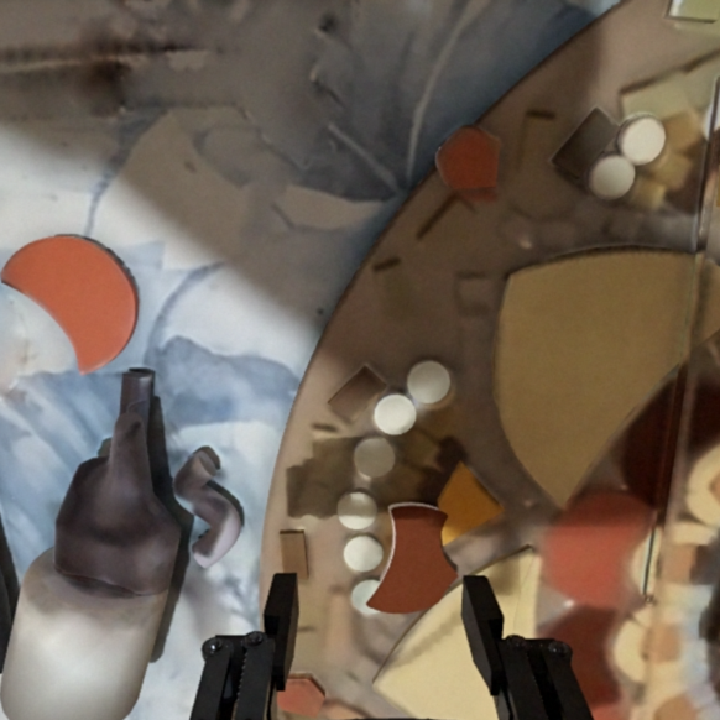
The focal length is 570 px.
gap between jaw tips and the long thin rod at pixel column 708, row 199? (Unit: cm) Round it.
Approximately 17 centimeters.

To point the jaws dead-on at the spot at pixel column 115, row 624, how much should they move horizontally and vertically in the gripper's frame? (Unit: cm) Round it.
Left by 9 centimeters / down by 2 centimeters.

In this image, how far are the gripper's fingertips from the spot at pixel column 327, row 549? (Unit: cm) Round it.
Approximately 5 centimeters.

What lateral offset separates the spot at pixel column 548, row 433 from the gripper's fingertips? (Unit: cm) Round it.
Right by 6 centimeters.

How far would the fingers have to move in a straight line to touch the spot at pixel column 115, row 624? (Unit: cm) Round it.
Approximately 9 centimeters.

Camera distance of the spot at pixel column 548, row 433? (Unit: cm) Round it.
Approximately 21 centimeters.

